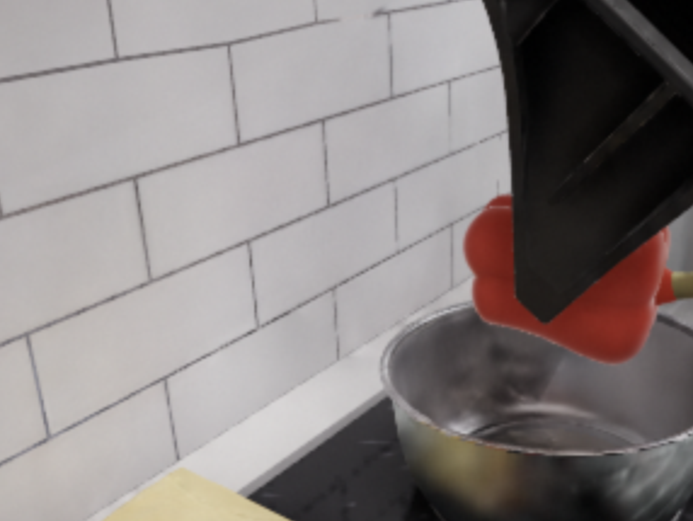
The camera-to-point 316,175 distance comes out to 0.40 m.
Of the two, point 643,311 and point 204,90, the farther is point 204,90.
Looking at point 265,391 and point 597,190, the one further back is point 265,391.
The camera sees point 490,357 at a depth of 0.37 m.
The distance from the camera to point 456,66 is 0.47 m.
